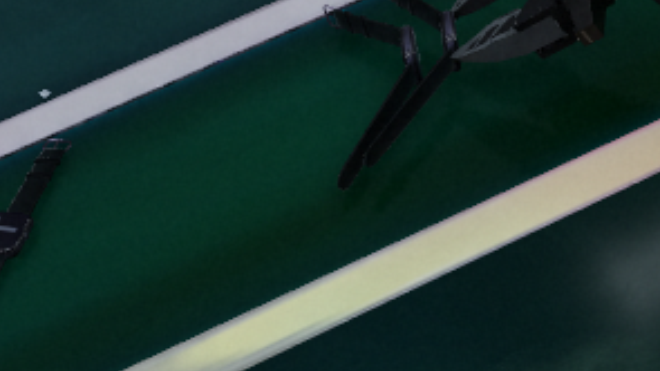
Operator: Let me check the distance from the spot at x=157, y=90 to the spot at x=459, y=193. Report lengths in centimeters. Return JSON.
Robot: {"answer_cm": 28.5}
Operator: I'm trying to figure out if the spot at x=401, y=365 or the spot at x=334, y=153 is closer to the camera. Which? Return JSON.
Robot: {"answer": "spot at x=401, y=365"}
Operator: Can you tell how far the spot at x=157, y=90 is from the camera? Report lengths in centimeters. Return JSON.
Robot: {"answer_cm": 93.8}
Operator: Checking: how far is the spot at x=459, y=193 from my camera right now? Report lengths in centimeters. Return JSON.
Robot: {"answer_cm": 81.0}
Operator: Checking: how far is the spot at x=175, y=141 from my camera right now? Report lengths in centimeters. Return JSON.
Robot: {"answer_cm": 89.1}
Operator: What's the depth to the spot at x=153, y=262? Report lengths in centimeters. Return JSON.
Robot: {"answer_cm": 80.6}
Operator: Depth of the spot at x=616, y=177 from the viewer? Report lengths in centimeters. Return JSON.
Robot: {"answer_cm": 79.5}
